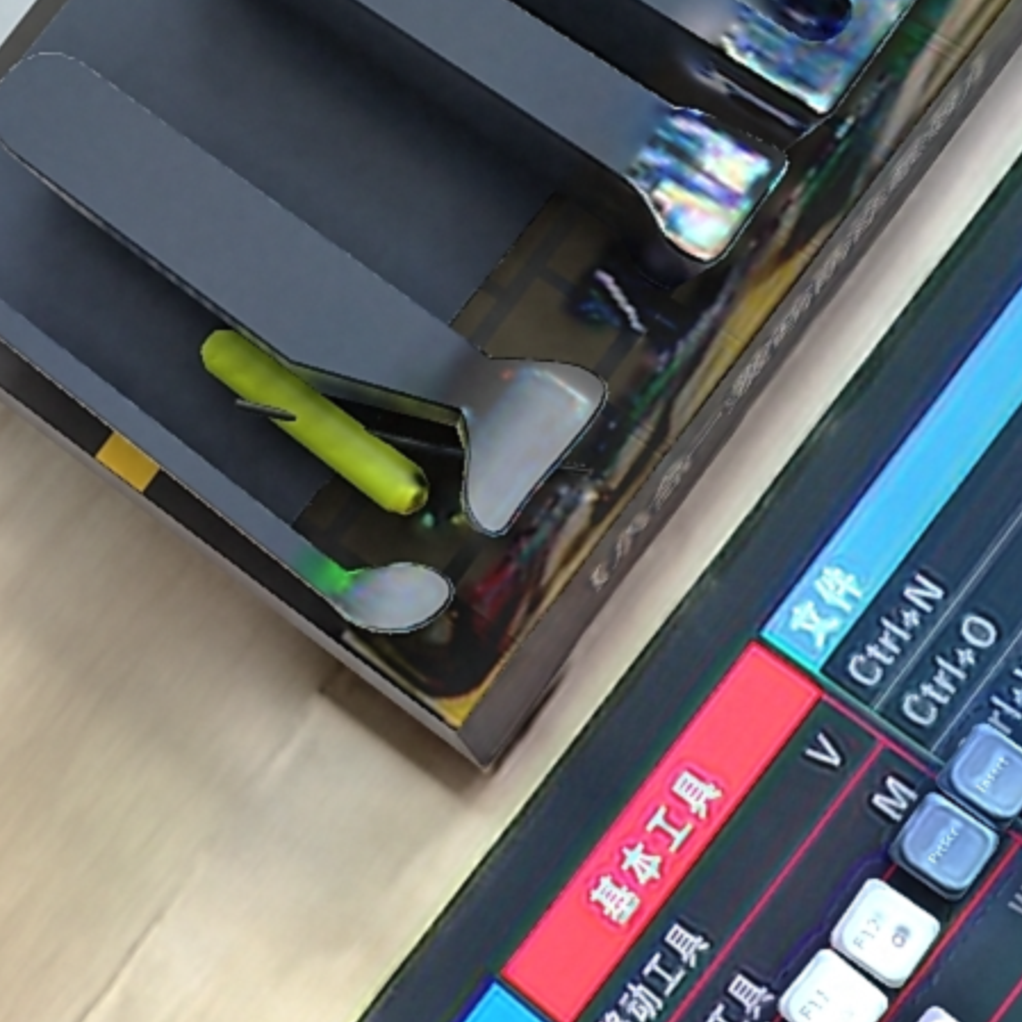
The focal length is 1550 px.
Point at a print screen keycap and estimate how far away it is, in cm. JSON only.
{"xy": [941, 852], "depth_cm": 32.6}
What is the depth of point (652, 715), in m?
0.353
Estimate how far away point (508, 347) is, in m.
0.333
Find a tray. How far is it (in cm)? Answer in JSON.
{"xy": [151, 233], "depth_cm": 31.2}
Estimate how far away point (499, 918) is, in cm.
35.1
